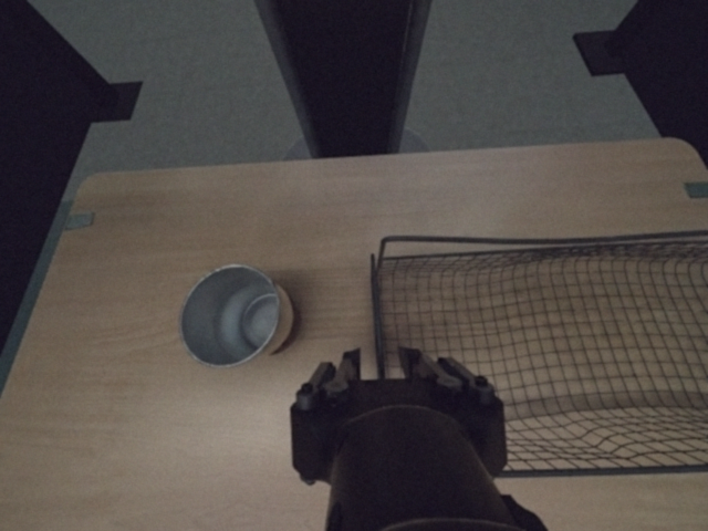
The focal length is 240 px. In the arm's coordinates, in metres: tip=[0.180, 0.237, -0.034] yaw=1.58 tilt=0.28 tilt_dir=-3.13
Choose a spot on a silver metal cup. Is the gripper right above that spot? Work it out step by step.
Silver metal cup: at (232, 333)
Spot straight below the gripper: (378, 348)
Error right in the picture ≈ -0.142 m
Error up in the picture ≈ 0.019 m
Picture right, in the arm's axes = (cos(yaw), sin(yaw)) = (cos(1.58), sin(1.58)) = (-0.009, 1.000)
Picture up, in the arm's axes = (-sin(yaw), cos(yaw)) = (-1.000, -0.009)
Move = error right × picture right + error up × picture up = -0.142 × (-0.009, 1.000) + 0.019 × (-1.000, -0.009) = (-0.018, -0.142) m
New position = tip + move = (0.180, 0.237) + (-0.018, -0.142) = (0.162, 0.095) m
Length of the move = √((-0.018)² + (-0.142)²) = 0.143 m
Lined up (within 0.02 m)? 0.143 ≥ 0.02, so no
